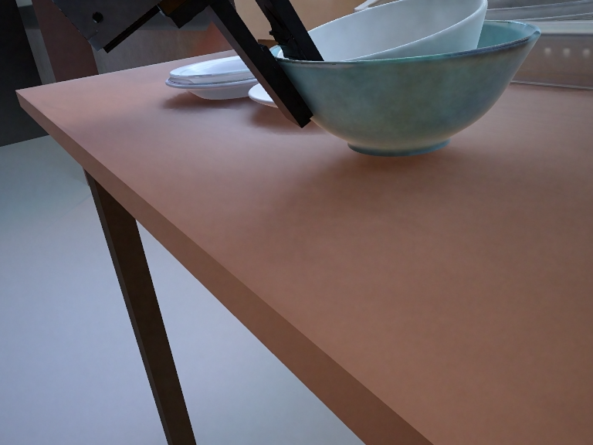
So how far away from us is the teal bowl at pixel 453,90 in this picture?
24.3 centimetres
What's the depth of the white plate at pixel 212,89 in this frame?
52.1 centimetres
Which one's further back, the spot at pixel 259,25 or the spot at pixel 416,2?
the spot at pixel 259,25
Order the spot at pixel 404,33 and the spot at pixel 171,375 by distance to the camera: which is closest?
the spot at pixel 404,33
